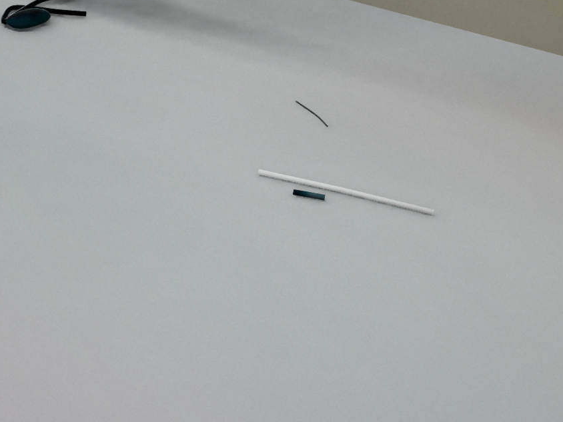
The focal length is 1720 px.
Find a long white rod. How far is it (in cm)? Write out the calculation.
Pixel: (402, 203)
Edge pixels: (258, 171), (434, 211)
Apparent size = √((434 − 258)² + (211 − 171)²) = 180 px
True size ≈ 21.7 cm
Depth = focal length × true size ÷ apparent size = 1720 × 21.7 ÷ 180 = 207.4 cm
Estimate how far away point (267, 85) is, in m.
2.309
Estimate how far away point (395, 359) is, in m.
1.758
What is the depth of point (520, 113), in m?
2.307
